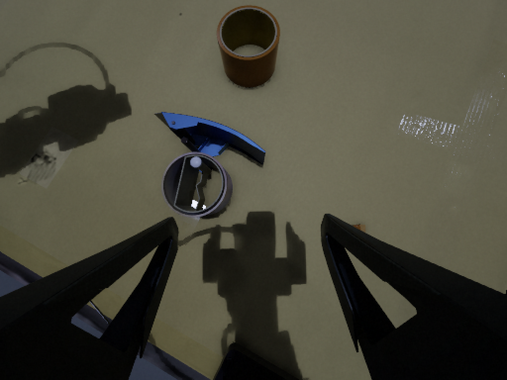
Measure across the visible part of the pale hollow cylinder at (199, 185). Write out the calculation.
Actual size ≈ 8.8 cm
Edges: (161, 185), (232, 185)
Size in the image = 232 − 161 = 71 px
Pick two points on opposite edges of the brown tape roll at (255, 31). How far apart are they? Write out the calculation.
Actual size ≈ 8.3 cm
Edges: (219, 46), (278, 46)
Size in the image = 278 − 219 = 59 px
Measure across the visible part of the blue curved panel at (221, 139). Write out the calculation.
Actual size ≈ 12.0 cm
Edges: (170, 129), (262, 148)
Size in the image = √((262 − 170)² + (148 − 129)²) = 94 px
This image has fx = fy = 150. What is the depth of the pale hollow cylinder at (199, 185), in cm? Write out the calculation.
Distance = focal length × actual size ÷ size in the image = 150 × 8.8 ÷ 71 = 18.6 cm
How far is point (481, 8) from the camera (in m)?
0.27
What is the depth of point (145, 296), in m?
0.07
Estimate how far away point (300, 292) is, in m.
0.22
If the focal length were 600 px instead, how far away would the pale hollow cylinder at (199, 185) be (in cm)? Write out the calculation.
Distance = focal length × actual size ÷ size in the image = 600 × 8.8 ÷ 71 = 74.4 cm
